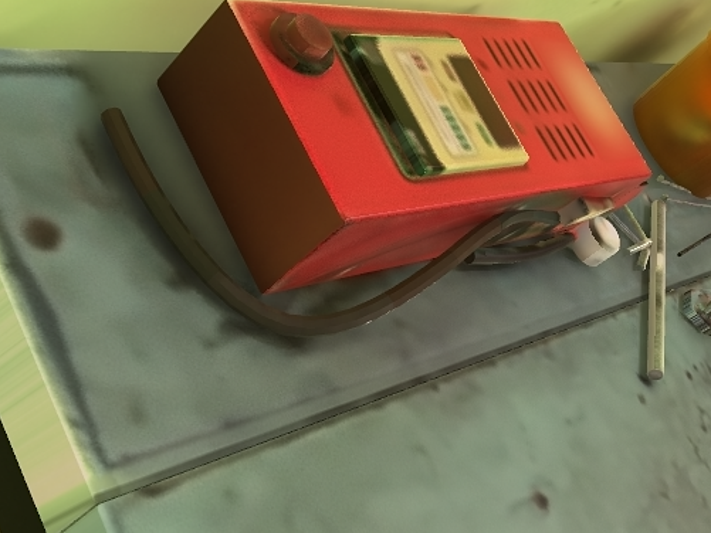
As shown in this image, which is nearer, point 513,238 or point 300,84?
point 300,84

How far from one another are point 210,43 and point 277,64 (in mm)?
30

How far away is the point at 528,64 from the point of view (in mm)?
544

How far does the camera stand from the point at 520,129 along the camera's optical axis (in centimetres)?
50.4

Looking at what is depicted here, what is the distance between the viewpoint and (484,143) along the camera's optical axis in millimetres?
469

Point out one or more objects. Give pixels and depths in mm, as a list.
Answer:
- red battery tester (264, 118): 409 mm
- long thin rod (654, 313): 596 mm

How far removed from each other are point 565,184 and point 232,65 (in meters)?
0.174

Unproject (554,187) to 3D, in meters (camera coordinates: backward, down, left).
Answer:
(-0.497, -0.036, -0.091)

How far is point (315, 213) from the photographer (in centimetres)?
39.8

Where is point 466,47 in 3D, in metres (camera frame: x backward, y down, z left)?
(-0.512, -0.104, -0.052)

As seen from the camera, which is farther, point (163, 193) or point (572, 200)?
point (572, 200)

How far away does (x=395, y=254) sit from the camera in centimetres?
46.3

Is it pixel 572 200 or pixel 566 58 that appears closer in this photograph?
pixel 572 200

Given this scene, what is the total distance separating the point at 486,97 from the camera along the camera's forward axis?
49.0cm

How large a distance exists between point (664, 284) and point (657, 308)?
0.025 m

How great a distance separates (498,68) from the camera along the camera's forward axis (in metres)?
0.522

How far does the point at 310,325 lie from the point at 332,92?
0.091m

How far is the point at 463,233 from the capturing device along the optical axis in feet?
1.596
